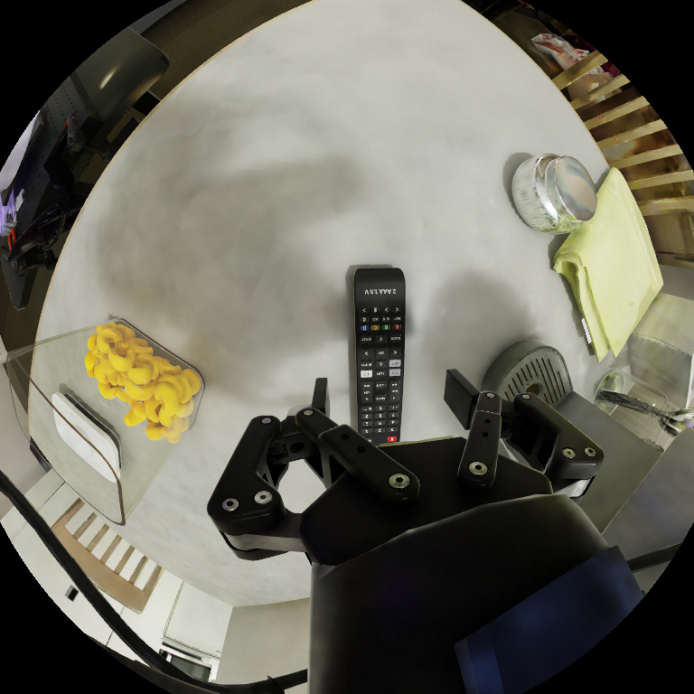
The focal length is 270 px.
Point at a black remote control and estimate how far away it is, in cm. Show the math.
Pixel: (372, 407)
Edges: (356, 356), (404, 356)
Apparent size = 404 - 356 = 48 px
Physical size ≈ 4.1 cm
Distance = focal length · physical size / apparent size = 270 · 4.1 / 48 = 23.1 cm
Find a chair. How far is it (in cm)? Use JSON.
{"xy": [158, 575], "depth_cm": 54.1}
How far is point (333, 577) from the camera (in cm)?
3.8
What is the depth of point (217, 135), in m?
0.181
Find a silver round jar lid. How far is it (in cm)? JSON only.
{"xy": [563, 182], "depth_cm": 14.1}
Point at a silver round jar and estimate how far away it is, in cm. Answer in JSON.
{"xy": [528, 197], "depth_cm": 17.6}
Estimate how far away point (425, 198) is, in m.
0.205
